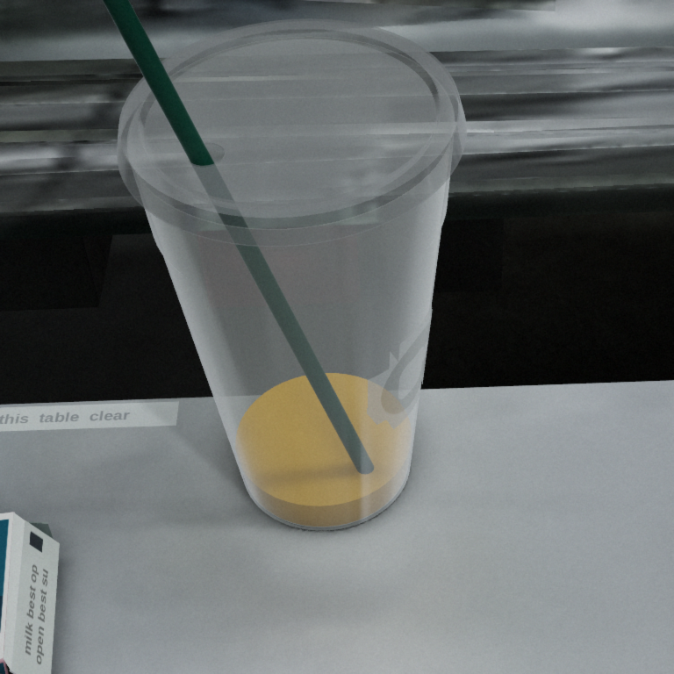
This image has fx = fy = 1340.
What distance separates the drinking straw located at <152, 64> from the camera?
1) 14 inches
2) 8 inches
1) 14 inches
Depth to pixel <3, 558>, please.
1) 32 inches
2) 101 inches
3) 18 inches
4) 57 inches
3) 18 inches
camera to pixel <71, 0> distance pls
1) 10 inches
2) 21 inches
3) 30 inches
4) 15 inches
3) 30 inches
How far off is pixel <463, 14> from whoever took this picture?
1) 42 inches
2) 29 inches
2) 29 inches
Checking: how far is pixel <463, 14> from the drinking straw located at <152, 64>?
1) 11 inches
2) 16 inches
2) 16 inches
How far is pixel <670, 33> from me, looking through this camera?
1) 28 inches
2) 40 inches
3) 19 inches
4) 13 inches
1) 28 inches
